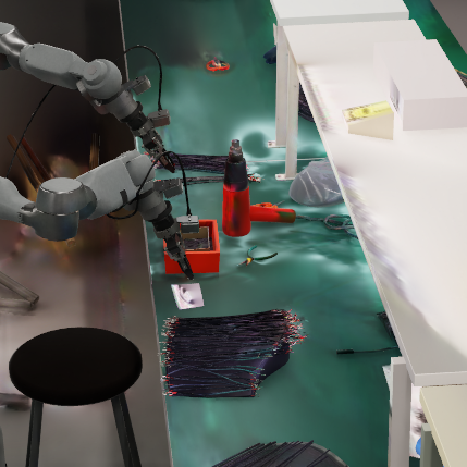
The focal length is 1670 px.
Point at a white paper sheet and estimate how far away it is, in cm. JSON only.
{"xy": [183, 300], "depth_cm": 384.1}
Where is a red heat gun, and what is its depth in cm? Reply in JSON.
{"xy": [235, 168], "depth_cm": 405.9}
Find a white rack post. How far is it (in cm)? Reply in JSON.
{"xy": [292, 97], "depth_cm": 433.9}
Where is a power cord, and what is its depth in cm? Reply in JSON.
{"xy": [344, 226], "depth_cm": 412.1}
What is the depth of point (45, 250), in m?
5.749
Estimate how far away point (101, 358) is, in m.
4.176
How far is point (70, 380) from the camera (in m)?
4.089
